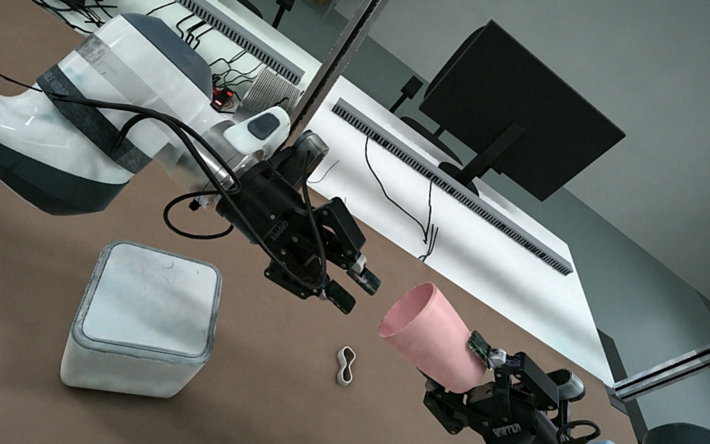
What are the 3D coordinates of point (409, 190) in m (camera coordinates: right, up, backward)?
(0.173, 0.100, -1.343)

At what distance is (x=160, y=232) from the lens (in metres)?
0.719

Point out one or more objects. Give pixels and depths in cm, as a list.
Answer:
- white figure eight band [342, 360]: 75.4 cm
- white square box [123, 318]: 47.6 cm
- pink cup [409, 320]: 49.9 cm

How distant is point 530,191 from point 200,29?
4.068 feet

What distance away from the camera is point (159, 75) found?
0.326m

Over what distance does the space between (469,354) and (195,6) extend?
1261 mm

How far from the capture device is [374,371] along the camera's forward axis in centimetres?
79.3

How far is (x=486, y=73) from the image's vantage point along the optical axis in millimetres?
1354

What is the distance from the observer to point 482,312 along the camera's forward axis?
1125 millimetres

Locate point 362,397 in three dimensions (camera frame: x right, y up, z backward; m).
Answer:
(0.013, -0.308, -0.741)

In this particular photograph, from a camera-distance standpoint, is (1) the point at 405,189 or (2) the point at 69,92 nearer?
(2) the point at 69,92

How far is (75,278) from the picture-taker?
1.948 ft

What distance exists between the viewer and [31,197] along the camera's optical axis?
0.314 m

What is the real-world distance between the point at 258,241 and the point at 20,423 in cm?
39.0

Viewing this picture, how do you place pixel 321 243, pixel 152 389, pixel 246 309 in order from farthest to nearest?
pixel 246 309 > pixel 152 389 > pixel 321 243

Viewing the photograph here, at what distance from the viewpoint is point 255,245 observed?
0.820 metres

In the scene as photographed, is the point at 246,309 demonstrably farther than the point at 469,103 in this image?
No

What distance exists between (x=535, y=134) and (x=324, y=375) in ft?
3.714
